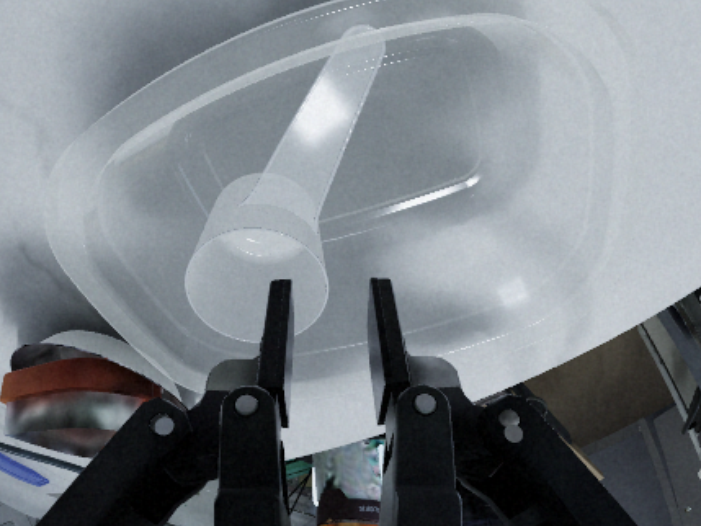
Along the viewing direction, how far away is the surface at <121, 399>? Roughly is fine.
0.19 meters
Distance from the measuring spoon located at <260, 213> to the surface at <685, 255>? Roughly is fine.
0.25 meters
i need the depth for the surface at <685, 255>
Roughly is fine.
0.20 meters
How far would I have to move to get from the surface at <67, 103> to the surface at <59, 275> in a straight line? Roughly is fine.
0.10 meters
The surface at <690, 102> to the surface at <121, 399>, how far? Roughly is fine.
0.33 meters
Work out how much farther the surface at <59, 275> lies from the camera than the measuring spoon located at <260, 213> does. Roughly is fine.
0.06 meters
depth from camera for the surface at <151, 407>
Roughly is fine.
0.08 meters
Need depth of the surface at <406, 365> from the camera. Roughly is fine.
0.09 meters
